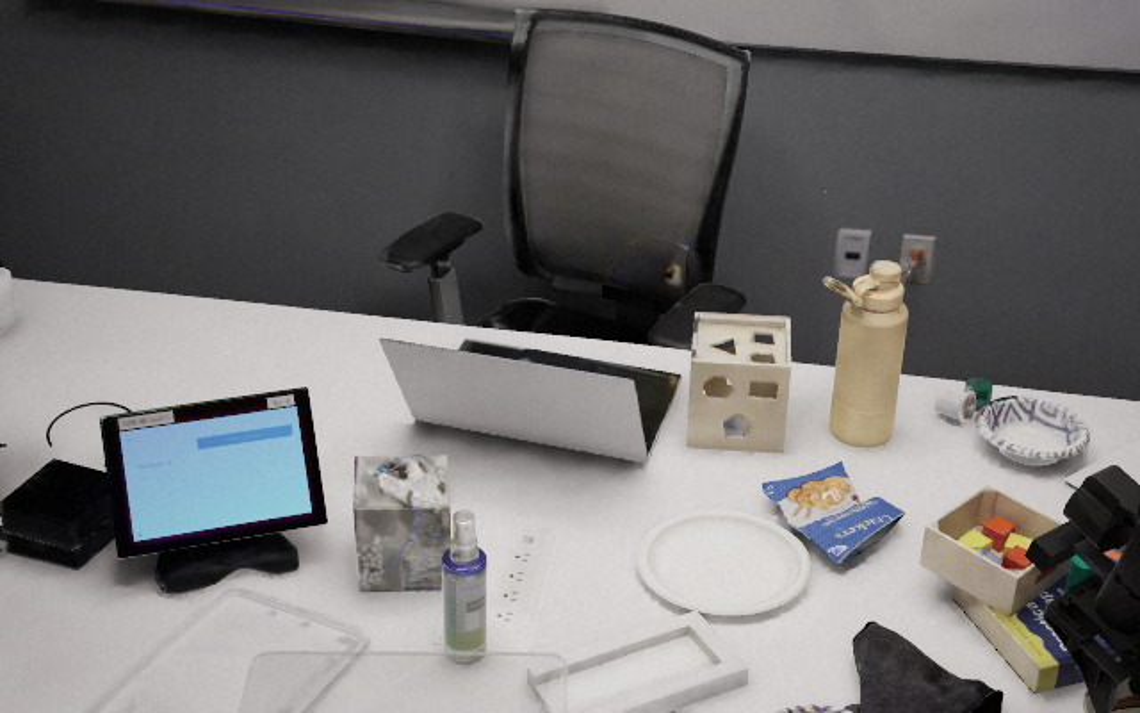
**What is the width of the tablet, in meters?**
~0.25 m

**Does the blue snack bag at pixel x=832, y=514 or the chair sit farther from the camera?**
The chair

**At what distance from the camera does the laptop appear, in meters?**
~2.16 m

